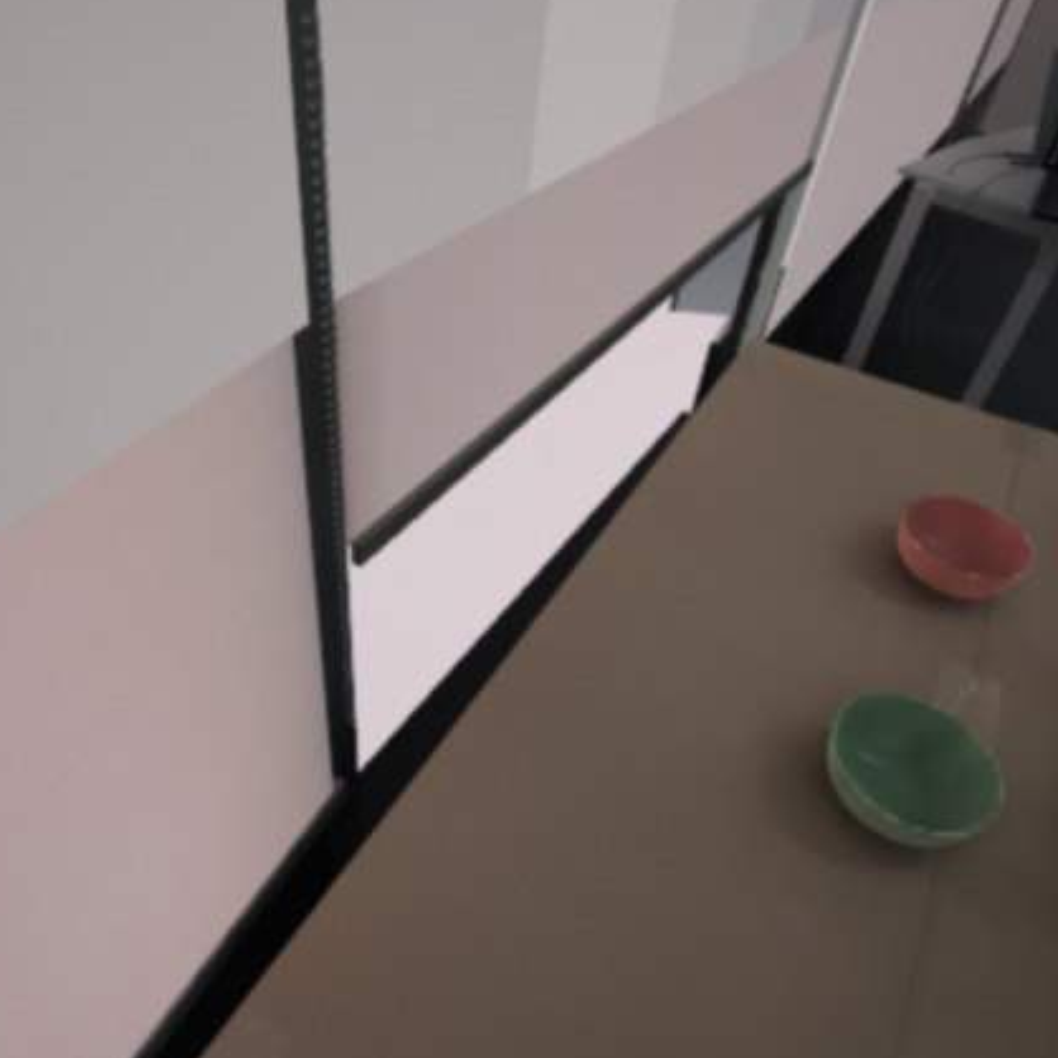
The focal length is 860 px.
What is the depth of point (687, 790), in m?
0.708
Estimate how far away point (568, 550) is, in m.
1.800
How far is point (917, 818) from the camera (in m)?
0.699
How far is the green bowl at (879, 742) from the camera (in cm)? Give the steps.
Physical span ≈ 13.6 cm
Edge pixels: (827, 769), (997, 769)
Span in the image = 997 - 827 = 170 px
Depth = focal length × physical span / span in the image = 860 × 13.6 / 170 = 68.8 cm
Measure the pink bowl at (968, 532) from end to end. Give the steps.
Physical span ≈ 13.5 cm
Edge pixels: (899, 527), (1029, 570)
Span in the image = √((1029 - 899)² + (570 - 527)²) = 137 px
